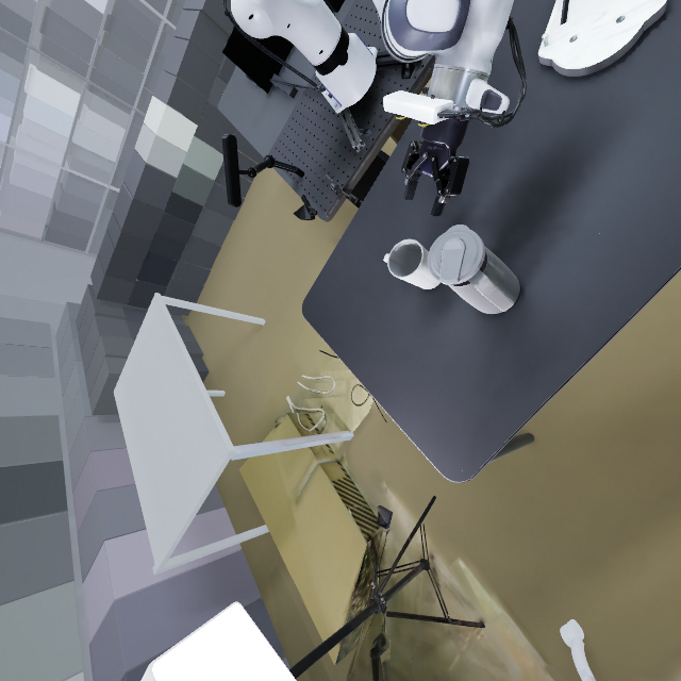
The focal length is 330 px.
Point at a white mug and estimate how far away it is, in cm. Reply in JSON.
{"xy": [413, 266], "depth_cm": 78.0}
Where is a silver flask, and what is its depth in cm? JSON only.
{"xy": [491, 295], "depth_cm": 50.5}
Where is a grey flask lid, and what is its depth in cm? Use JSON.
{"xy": [462, 252], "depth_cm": 49.3}
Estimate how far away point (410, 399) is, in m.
0.78
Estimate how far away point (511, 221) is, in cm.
68.3
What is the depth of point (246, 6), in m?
0.69
